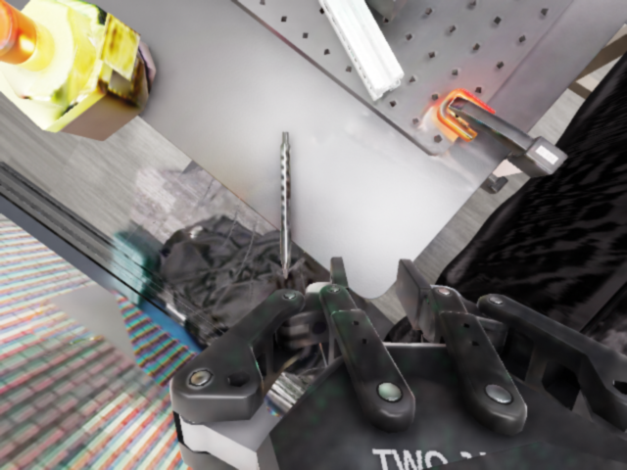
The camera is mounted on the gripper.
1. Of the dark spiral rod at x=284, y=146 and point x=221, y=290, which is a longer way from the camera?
point x=221, y=290
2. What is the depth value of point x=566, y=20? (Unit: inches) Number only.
9.9
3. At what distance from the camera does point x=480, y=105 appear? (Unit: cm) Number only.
24.6
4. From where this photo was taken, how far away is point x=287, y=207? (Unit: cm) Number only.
28.9
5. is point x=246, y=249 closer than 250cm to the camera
Yes.
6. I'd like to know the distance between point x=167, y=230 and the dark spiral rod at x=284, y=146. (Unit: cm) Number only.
111.6
